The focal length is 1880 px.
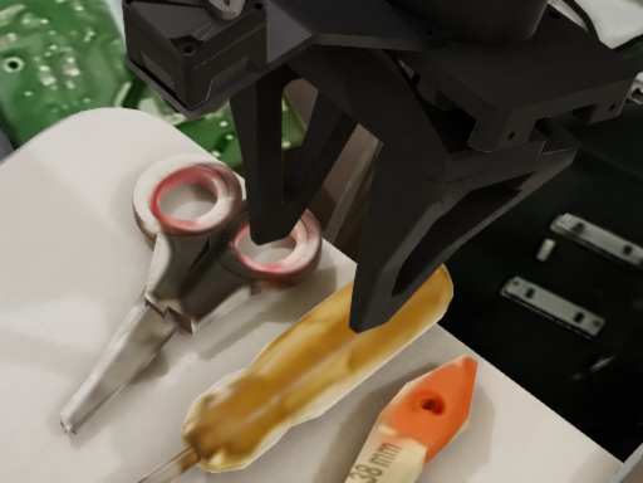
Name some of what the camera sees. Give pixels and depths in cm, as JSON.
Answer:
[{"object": "yellow handled screwdriver", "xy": [295, 389], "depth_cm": 58.0}, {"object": "paint brush", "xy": [447, 388], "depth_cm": 59.5}]

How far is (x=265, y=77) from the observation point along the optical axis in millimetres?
516

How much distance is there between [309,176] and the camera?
1.839ft

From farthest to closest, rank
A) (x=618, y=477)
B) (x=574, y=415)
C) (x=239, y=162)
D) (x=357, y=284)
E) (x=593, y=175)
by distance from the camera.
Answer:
(x=593, y=175)
(x=574, y=415)
(x=239, y=162)
(x=618, y=477)
(x=357, y=284)

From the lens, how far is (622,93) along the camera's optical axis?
0.502 m

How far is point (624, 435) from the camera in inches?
55.09

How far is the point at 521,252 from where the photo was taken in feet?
4.911

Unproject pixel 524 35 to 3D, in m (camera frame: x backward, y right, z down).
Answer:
(-0.494, 0.053, -0.054)

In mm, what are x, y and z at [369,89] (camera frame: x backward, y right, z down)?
(-487, 13, -39)

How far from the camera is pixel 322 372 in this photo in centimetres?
58.3

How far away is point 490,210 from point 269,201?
67 mm

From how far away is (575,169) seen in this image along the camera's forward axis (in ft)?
5.069

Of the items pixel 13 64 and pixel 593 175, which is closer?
pixel 13 64

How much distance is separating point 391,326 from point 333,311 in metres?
0.019

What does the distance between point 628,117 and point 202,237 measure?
1000mm

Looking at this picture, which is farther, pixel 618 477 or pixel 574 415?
pixel 574 415

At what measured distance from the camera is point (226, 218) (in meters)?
0.639

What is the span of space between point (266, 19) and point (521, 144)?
0.092 m
